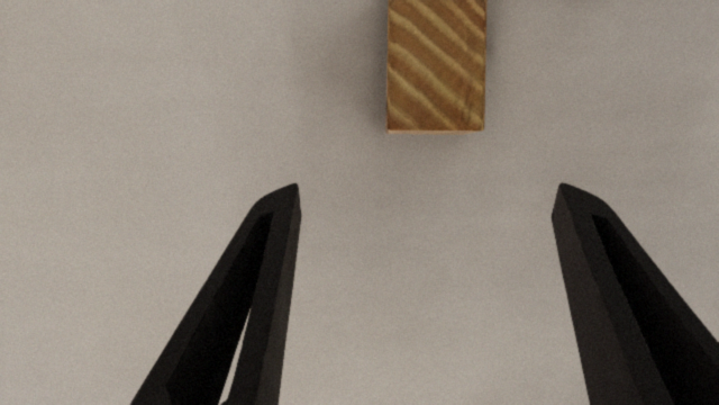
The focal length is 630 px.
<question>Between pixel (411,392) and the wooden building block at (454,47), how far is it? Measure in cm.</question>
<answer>23.5 cm</answer>
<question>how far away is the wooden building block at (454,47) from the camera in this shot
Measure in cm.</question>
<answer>15.6 cm</answer>
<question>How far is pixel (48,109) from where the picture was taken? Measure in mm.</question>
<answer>192 mm</answer>
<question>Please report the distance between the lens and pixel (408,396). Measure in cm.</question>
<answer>34.9 cm</answer>
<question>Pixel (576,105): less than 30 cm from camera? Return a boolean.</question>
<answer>True</answer>
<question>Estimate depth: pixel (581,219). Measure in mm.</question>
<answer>111 mm</answer>
